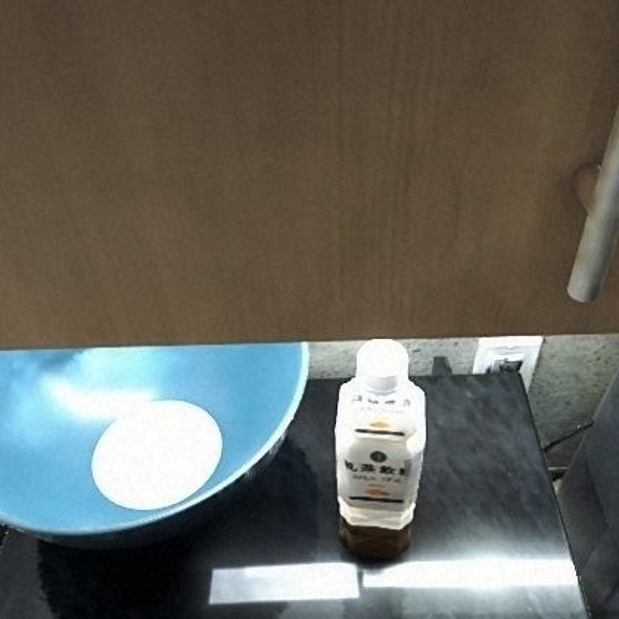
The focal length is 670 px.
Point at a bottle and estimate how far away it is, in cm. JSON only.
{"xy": [383, 526], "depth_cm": 51.2}
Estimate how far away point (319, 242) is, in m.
0.27
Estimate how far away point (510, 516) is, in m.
0.58
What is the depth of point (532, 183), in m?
0.25
